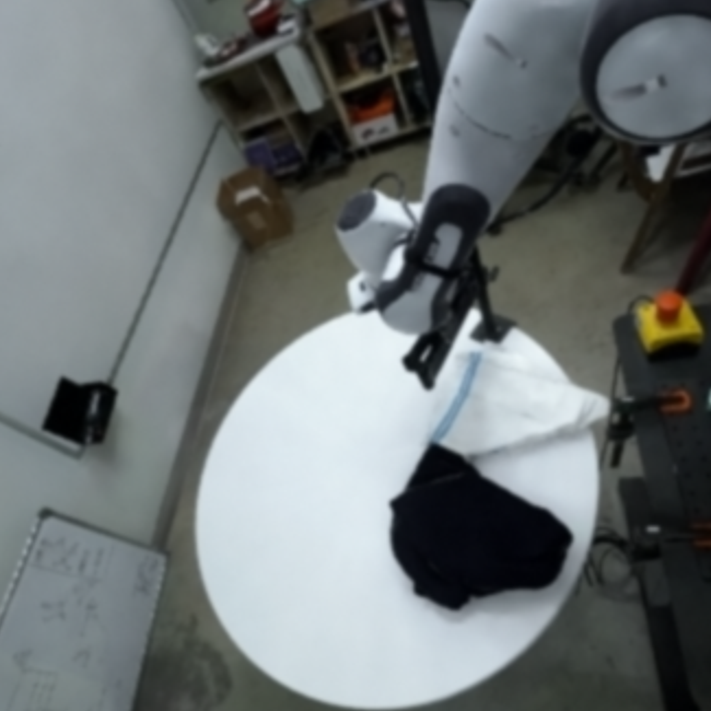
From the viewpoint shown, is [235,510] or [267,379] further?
[267,379]

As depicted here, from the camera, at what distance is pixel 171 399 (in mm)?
2162

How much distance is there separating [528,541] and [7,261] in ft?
5.57

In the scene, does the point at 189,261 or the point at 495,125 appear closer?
the point at 495,125

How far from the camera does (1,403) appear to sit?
4.821 feet

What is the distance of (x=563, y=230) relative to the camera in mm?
2161

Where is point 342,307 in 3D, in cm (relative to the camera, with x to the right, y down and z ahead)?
(-6.4, -23.9, 240.7)

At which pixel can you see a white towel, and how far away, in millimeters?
[504,418], 975 millimeters

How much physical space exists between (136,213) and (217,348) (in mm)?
743

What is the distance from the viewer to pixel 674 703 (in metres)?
1.13

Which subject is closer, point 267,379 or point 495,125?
point 495,125

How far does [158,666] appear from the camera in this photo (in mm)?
1713

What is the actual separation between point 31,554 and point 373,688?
47.91 inches

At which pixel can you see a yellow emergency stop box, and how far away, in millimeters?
[688, 335], 768 millimeters

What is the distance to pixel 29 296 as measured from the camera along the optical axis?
160.8 centimetres

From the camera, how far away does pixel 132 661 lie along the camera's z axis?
1.71 metres

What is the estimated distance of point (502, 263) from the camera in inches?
86.00

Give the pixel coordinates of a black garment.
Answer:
(453, 541)

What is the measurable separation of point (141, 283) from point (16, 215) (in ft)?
1.75

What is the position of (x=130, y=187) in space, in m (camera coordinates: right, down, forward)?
(-0.967, -0.725, 2.112)
